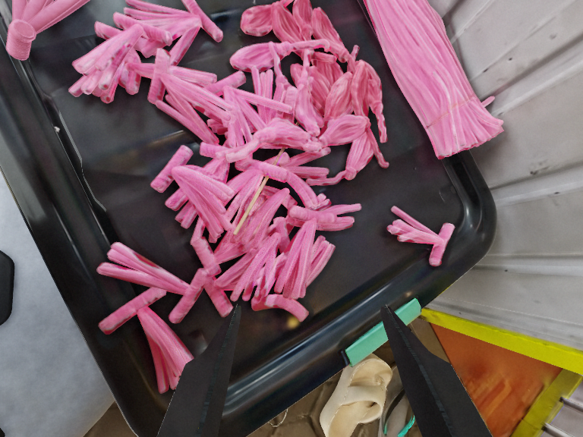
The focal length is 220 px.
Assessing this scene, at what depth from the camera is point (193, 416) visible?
2.79 inches

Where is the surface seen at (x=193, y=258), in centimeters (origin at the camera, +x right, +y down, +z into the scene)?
(-9.8, 4.0, 21.9)

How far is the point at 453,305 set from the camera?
51.1 cm

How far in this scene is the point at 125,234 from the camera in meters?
0.208

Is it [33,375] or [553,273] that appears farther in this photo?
[553,273]

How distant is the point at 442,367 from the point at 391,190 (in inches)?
9.23

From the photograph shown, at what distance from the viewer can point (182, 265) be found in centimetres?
21.6

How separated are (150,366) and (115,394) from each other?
29 mm

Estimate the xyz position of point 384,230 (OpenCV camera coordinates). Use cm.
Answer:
(11.5, 1.5, 27.1)

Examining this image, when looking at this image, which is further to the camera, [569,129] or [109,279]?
[569,129]

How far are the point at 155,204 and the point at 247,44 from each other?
219 mm

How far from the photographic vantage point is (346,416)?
580mm

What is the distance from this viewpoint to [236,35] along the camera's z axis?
26.6 centimetres

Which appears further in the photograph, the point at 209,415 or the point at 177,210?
the point at 177,210

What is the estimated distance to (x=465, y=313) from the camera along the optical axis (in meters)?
0.479

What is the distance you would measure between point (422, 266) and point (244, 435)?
26.8cm

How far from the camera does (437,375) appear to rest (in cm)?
8.1
